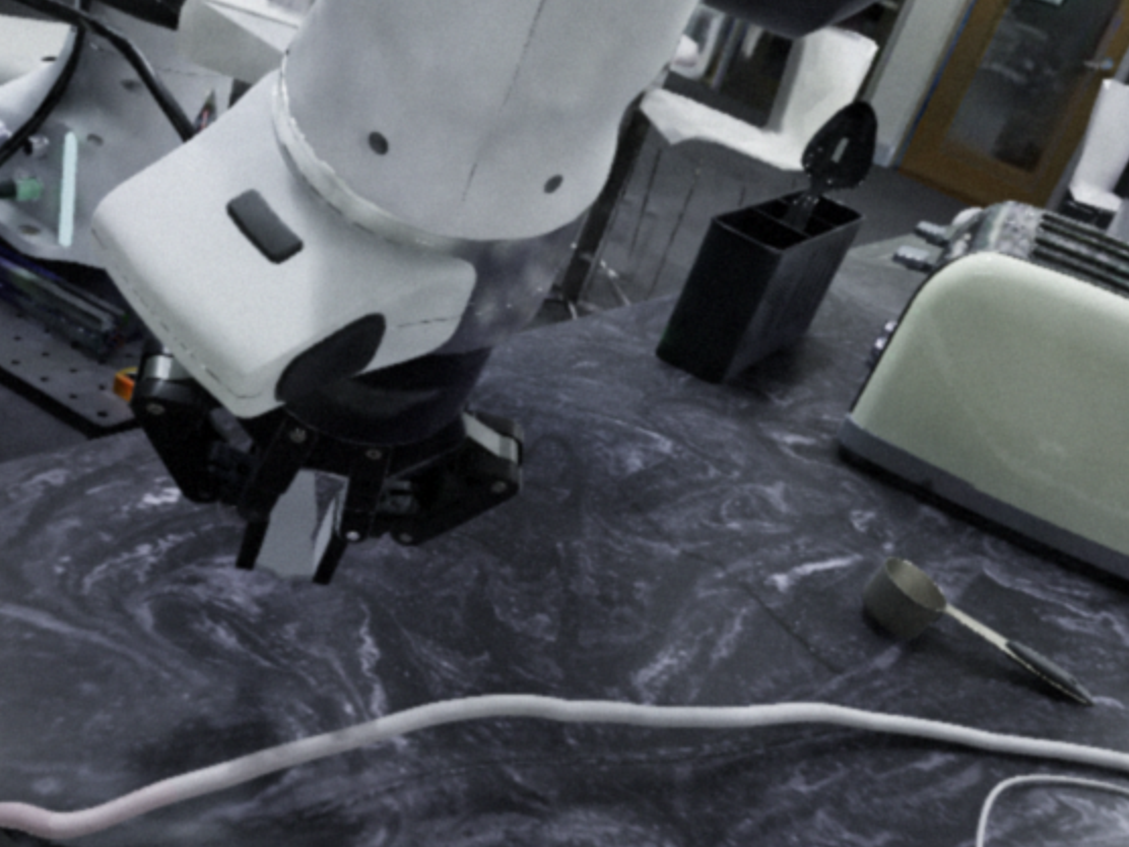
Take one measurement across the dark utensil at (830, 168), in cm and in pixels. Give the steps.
Actual size: about 5.3 cm
Edge pixels: (806, 144), (850, 188)
Size in the image = sqrt((850 - 806)^2 + (188 - 144)^2) = 62 px
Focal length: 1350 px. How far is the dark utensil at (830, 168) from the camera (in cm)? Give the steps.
Distance = focal length * actual size / size in the image = 1350 * 5.3 / 62 = 115.4 cm
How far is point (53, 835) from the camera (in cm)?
43.9
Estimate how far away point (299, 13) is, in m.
0.42
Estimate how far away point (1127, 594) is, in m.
0.93
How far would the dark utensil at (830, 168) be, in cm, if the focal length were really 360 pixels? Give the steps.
Distance = focal length * actual size / size in the image = 360 * 5.3 / 62 = 30.8 cm
